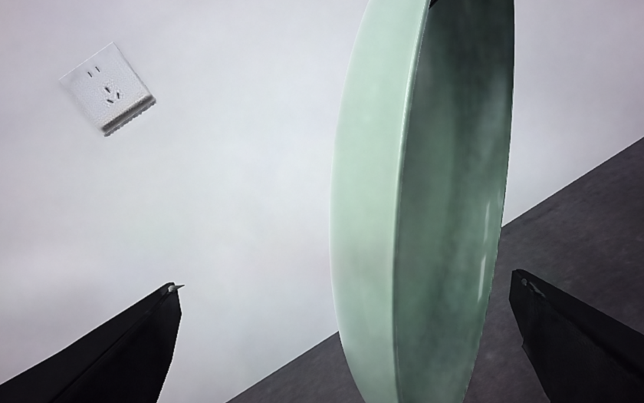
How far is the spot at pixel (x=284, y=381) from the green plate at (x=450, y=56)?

62cm.

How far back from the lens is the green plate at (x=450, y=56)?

22cm.

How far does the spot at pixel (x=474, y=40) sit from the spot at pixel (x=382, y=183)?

17cm.

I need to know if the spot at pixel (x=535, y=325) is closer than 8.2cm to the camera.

No.

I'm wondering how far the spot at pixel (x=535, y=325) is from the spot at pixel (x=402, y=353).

10cm.

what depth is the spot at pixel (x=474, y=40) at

23cm.

